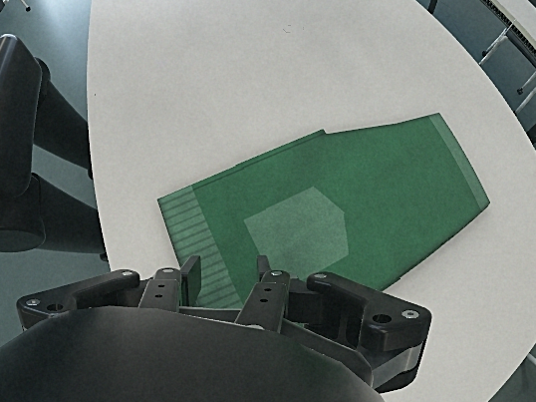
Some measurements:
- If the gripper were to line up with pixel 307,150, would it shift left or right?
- My answer: right.
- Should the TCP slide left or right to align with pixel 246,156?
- Right, I think.
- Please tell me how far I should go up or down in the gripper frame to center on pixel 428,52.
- Shift 25.3 cm up.
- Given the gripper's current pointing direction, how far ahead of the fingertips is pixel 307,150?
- I'd say 8.0 cm.
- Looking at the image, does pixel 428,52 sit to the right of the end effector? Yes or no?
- Yes.
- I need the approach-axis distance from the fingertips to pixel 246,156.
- Estimated 8.7 cm.
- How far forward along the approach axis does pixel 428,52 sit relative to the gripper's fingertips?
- Looks like 15.6 cm.
